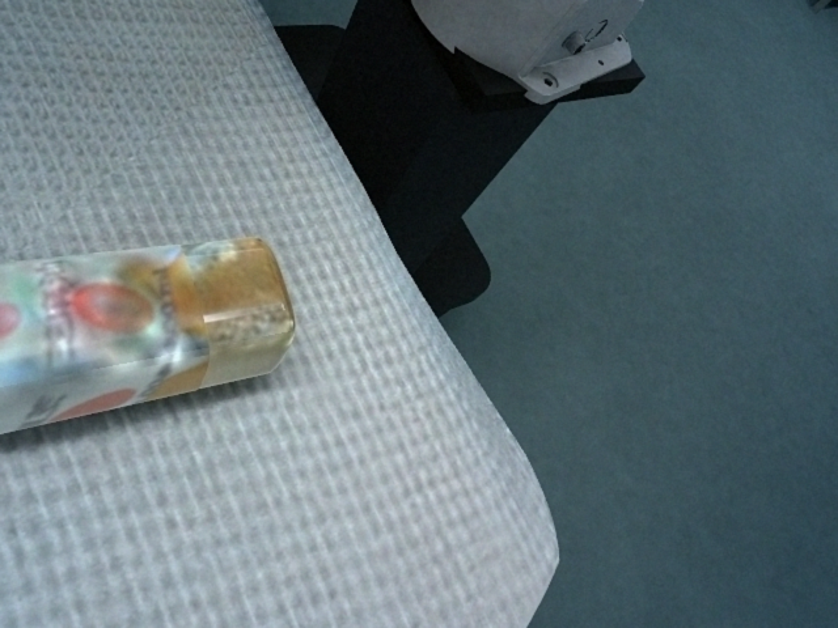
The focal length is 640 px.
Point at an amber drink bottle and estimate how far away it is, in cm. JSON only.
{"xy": [187, 326], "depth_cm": 26.3}
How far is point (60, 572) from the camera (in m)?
0.256
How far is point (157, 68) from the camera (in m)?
0.384
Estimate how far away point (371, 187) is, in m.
0.613
